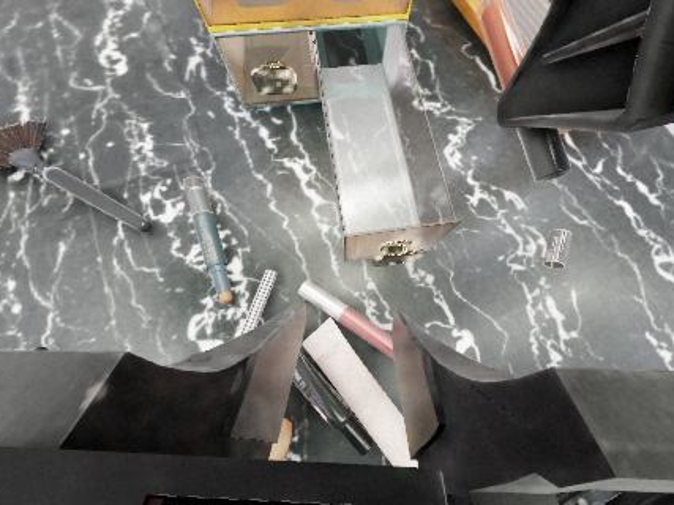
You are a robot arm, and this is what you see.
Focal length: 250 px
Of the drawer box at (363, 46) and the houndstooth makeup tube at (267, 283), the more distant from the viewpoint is the drawer box.
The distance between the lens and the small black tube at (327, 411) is 7.2 inches.
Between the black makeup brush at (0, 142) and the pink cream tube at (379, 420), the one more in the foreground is the pink cream tube.
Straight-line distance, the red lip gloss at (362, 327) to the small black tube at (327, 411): 2.5 inches.
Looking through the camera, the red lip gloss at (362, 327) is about 7.8 inches away.
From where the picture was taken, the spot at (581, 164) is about 9.8 inches away.
